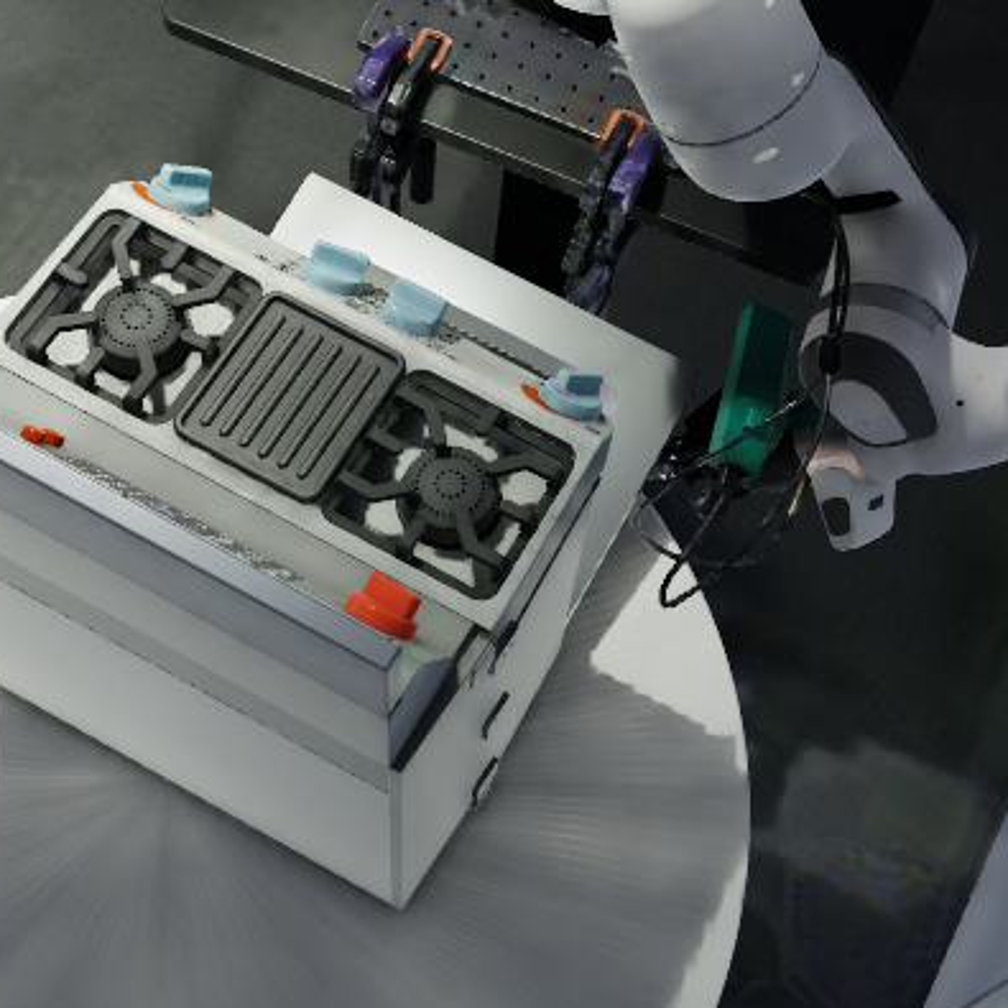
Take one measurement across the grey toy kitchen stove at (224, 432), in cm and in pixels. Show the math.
Physical size ≈ 49.6 cm
Endpoints: (72, 724), (351, 191)
Size in pixels = √((351 − 72)² + (724 − 191)²) = 602 px
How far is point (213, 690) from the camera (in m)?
1.140
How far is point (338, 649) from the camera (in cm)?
94.6
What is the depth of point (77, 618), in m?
1.159
